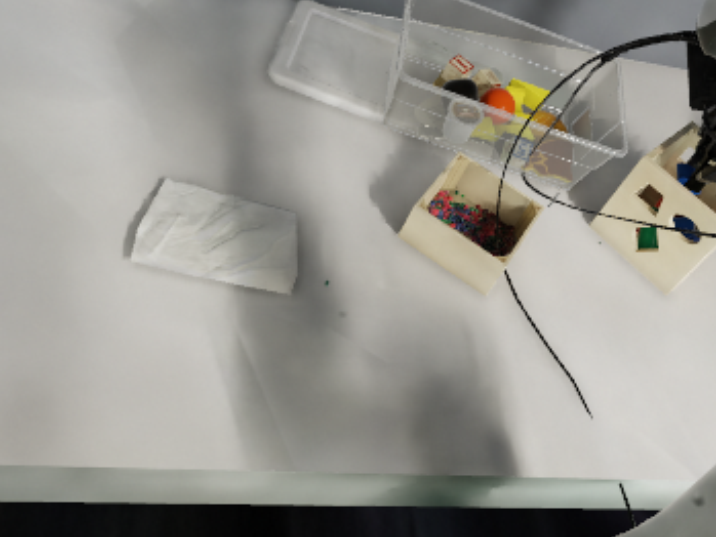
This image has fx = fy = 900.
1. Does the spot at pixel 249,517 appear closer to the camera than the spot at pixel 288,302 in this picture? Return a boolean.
false
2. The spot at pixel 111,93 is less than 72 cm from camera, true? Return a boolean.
false
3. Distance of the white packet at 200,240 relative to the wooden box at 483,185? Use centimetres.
38.4 cm
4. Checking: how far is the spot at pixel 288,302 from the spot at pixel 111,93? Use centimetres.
36.6 cm
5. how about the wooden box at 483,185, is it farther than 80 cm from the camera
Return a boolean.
true
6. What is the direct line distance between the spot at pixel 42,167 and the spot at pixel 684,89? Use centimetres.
106.6 cm
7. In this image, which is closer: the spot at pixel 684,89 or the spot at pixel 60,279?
the spot at pixel 60,279
